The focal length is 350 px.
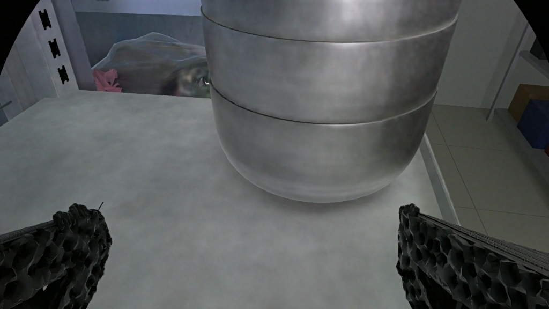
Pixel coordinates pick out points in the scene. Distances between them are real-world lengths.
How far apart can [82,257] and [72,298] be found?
0.010 m

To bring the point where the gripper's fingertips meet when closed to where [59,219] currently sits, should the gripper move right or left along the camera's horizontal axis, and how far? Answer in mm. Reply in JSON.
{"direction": "left", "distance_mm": 44}

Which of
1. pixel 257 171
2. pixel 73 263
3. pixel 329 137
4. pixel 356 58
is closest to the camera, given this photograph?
pixel 73 263

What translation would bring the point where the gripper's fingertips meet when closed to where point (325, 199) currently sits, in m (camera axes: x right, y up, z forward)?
(0.034, -0.002, 0.084)

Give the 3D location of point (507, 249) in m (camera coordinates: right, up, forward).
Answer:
(0.042, -0.017, 0.064)

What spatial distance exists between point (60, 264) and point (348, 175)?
5.03 inches

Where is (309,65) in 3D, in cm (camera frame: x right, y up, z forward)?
(1.4, 3.6, 14.3)

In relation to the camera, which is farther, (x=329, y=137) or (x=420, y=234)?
(x=329, y=137)

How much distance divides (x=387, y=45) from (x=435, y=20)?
0.024 meters

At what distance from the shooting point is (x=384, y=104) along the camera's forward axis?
0.156 meters

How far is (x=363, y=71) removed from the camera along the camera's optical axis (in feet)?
0.472

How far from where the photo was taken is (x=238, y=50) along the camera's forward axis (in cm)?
15.4

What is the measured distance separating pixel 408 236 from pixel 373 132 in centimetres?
7.5

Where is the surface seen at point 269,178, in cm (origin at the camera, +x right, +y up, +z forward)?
(-0.2, -1.3, 18.7)

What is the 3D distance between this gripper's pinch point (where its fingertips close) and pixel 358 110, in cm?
7.8

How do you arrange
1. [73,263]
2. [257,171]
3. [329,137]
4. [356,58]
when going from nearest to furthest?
[73,263]
[356,58]
[329,137]
[257,171]

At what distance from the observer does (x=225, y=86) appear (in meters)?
0.174

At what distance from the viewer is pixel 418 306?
92 mm

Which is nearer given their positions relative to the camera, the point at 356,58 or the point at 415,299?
the point at 415,299

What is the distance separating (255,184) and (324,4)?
0.353 ft

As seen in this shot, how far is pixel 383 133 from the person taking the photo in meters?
0.165

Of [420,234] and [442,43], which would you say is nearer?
[420,234]

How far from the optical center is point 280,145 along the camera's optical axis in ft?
0.557

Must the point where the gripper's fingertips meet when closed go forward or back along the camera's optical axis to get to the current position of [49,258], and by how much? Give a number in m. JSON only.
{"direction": "back", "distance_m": 0.026}

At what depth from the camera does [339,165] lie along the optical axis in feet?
0.562

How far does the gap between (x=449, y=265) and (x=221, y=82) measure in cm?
13.3

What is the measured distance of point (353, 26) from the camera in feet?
0.437
